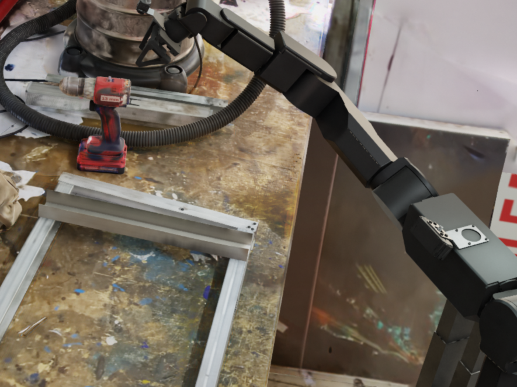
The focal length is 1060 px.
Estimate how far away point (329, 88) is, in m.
2.408
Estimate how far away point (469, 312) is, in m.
2.079
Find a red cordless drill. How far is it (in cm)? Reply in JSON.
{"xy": [97, 149], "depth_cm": 242.6}
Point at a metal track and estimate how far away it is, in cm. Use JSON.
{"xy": [201, 242], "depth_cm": 218.6}
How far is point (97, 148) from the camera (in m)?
2.427
